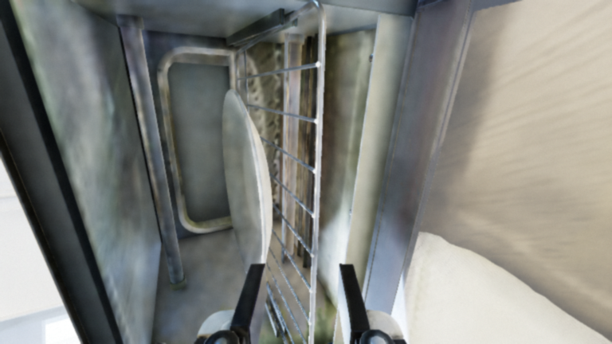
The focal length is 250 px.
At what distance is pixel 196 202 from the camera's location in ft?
1.091

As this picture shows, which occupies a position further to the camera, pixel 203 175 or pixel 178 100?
pixel 203 175

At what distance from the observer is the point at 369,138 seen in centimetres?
15.0

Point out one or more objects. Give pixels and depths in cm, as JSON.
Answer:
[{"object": "white plate", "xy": [256, 193], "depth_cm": 22.8}, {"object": "wire oven rack", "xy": [312, 290], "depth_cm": 14.3}]

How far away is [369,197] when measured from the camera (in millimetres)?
166

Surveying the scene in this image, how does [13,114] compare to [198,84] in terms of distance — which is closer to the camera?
[13,114]

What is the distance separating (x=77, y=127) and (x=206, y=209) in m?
0.234

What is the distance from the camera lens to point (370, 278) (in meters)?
0.188

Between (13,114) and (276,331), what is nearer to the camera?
(13,114)

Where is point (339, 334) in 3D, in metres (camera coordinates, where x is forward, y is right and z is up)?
(0.214, 0.029, -0.140)

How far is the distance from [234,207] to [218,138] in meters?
0.091

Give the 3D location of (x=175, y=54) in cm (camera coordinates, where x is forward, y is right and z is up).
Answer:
(25.9, -13.5, 12.2)

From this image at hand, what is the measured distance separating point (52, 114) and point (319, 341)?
0.773 feet

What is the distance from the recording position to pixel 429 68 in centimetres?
12.1

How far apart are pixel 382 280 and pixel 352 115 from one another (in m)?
0.120

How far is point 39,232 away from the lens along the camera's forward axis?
0.361 ft

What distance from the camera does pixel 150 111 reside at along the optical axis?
192 millimetres

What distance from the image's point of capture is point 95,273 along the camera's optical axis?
5.12 inches
